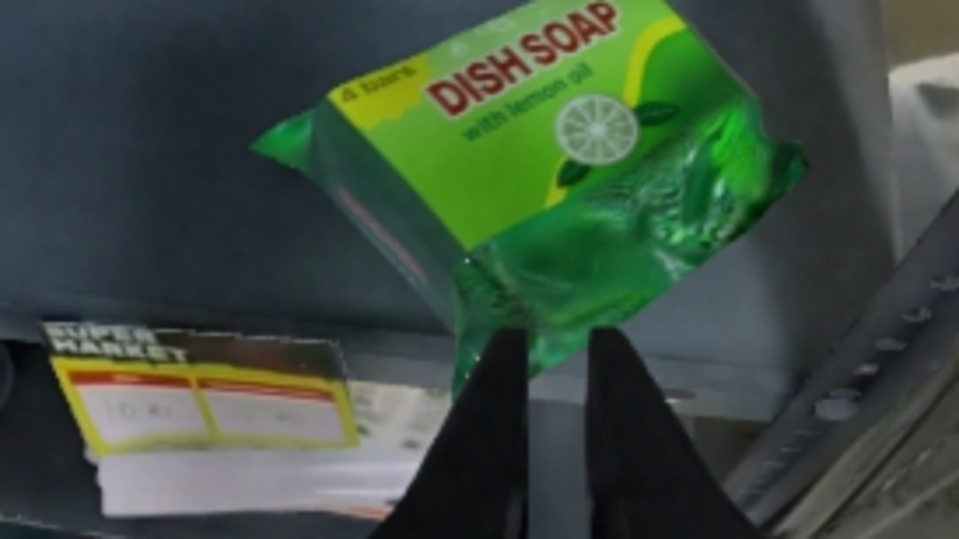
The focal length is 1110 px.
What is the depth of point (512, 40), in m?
0.301
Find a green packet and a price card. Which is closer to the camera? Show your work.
Green packet: pixel (649, 162), depth ≈ 29.0 cm
Price card: pixel (306, 407), depth ≈ 36.5 cm
Depths: 29.0 < 36.5
Closer: green packet
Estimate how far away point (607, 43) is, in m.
0.303
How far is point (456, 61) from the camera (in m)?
0.296
